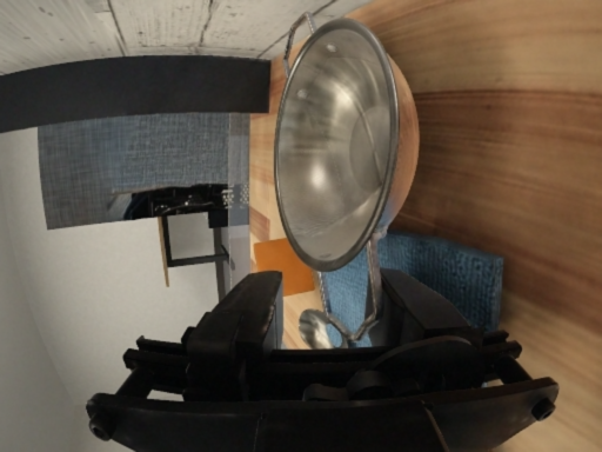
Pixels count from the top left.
The z-distance from the camera to the silver metal bowl at (339,195) is fourteen centimetres.
The z-distance from the camera to point (395,369) is five centimetres.
The z-distance from the camera to point (363,68) is eleven centimetres.
The z-distance from the camera to point (164,350) is six centimetres.
The z-distance from the camera to point (497,373) is six centimetres.
The z-distance from the camera to point (382,251) is twelve centimetres.
The Euclidean distance from the silver metal bowl at (339,195) to point (382,251) measures four centimetres.
